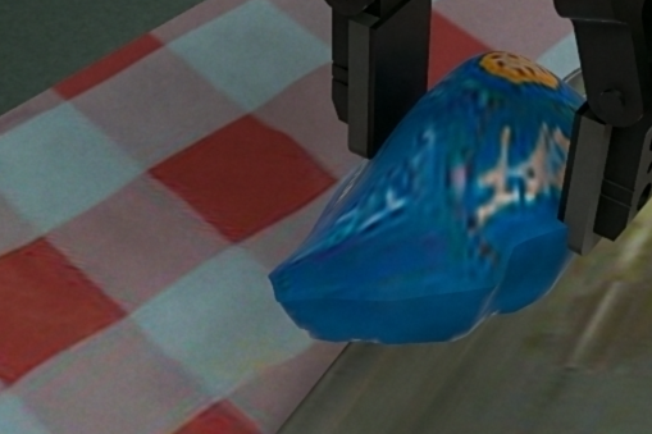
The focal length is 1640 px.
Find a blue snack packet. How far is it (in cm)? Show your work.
Position in the image: (438, 236)
Edges: (377, 152), (535, 300)
Size in the image = sqrt((535 - 377)^2 + (300 - 152)^2) = 216 px
Physical size ≈ 4.6 cm
Distance = focal length * physical size / size in the image = 1640 * 4.6 / 216 = 34.9 cm
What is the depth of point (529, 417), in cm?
43.5
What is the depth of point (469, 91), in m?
0.349
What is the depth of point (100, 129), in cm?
50.9
